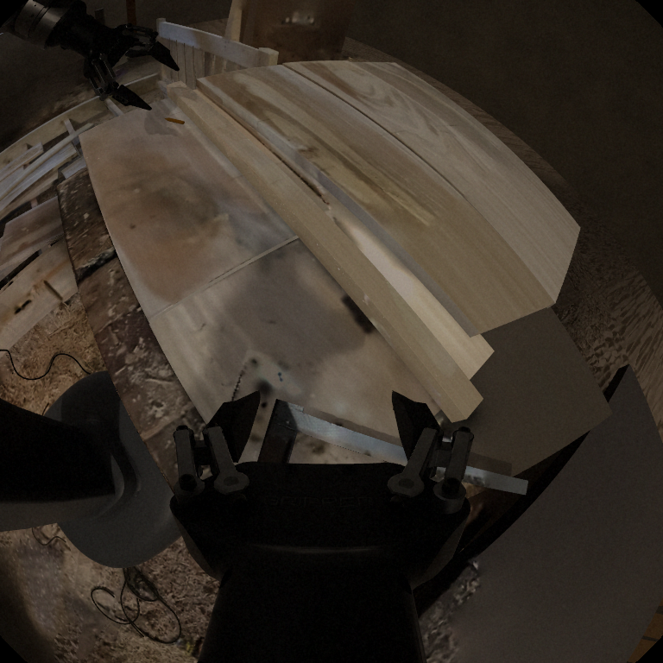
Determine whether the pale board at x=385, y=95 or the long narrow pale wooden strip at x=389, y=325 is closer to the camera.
the long narrow pale wooden strip
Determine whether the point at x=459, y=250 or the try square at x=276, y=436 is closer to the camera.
the try square at x=276, y=436
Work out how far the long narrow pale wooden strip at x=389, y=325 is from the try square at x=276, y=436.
approx. 16.2 centimetres
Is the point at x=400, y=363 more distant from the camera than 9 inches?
yes
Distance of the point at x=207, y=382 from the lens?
approx. 29.1 centimetres
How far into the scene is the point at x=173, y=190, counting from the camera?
approx. 37.5 centimetres
